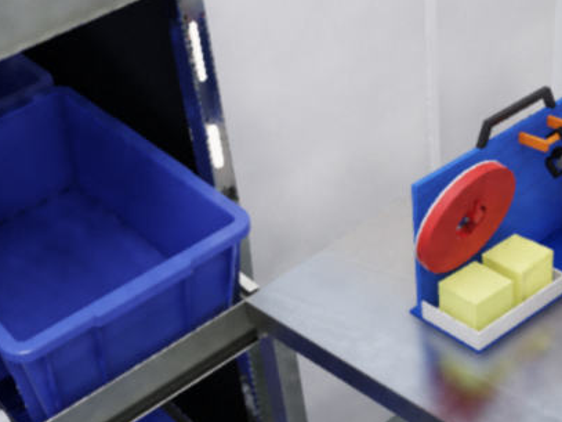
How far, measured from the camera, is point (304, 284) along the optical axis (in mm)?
1264

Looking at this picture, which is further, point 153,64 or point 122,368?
point 153,64

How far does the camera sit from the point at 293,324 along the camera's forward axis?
3.926ft

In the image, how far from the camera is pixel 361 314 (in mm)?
1197

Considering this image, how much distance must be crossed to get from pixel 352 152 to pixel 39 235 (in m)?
0.569

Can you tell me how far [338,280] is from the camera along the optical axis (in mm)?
1263

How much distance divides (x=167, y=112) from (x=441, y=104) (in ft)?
1.803

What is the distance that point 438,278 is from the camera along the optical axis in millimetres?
1160

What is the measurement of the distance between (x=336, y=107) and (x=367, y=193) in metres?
0.204

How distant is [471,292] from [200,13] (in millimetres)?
478

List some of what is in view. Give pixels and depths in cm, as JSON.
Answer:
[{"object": "yellow block", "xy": [490, 289], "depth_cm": 110.7}, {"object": "blue bin", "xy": [31, 256], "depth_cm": 138.4}, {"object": "red disc", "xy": [432, 252], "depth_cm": 107.9}]

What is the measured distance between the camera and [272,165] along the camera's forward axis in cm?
154.7

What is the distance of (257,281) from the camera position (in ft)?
5.301

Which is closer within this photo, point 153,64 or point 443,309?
point 443,309

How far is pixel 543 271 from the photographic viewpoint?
1156 millimetres

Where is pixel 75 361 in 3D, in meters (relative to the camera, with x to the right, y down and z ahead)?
(-0.245, 0.179, 1.095)

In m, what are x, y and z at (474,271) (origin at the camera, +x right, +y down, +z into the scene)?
(0.225, 0.073, 1.138)
